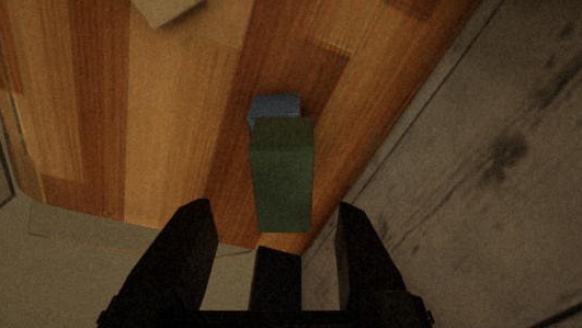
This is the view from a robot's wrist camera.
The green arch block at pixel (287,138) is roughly 1.2 in across.
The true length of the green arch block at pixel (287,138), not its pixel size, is 2.5 in.
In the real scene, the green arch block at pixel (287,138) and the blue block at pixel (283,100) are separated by 1.6 in, point to point.
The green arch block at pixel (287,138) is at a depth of 4.9 in.
